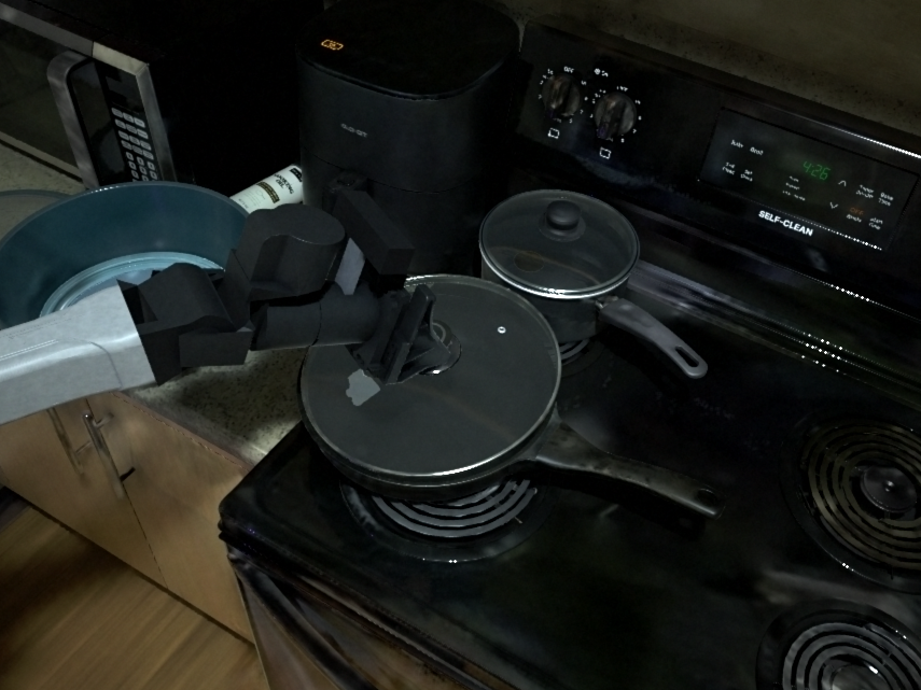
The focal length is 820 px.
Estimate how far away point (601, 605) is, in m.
0.782
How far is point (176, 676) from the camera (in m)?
1.547
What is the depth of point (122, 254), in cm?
106.8
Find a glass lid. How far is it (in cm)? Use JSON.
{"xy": [547, 244], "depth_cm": 96.6}
